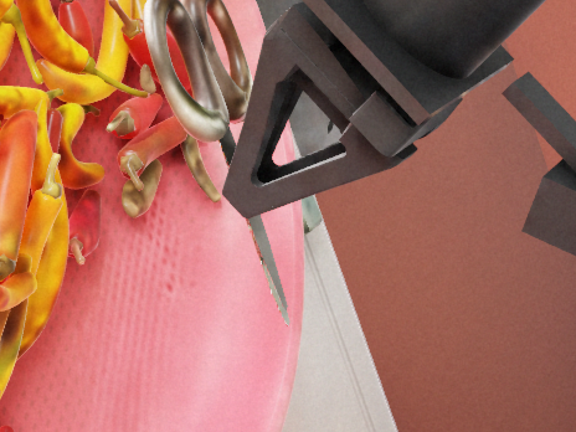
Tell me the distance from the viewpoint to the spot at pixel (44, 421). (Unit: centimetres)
75.9
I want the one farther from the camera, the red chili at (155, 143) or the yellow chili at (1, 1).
red chili
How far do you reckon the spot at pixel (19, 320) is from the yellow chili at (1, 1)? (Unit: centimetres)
11.7
